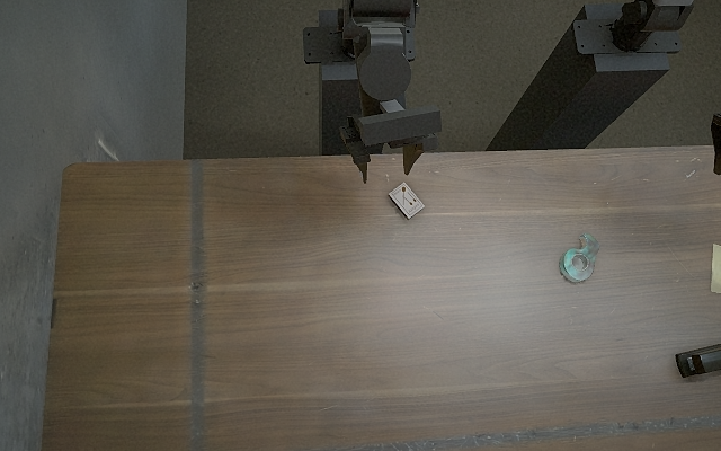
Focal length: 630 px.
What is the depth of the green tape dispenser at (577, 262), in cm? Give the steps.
Real size ~ 8.0 cm
Edge pixels: (565, 276), (598, 242)
Apparent size = sqrt((598 - 565)**2 + (276 - 242)**2) = 47 px
Depth = focal length * real size / apparent size = 630 * 8.0 / 47 = 107.2 cm
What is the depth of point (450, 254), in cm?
104.1
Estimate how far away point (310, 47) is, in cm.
112.1
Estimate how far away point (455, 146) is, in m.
2.032
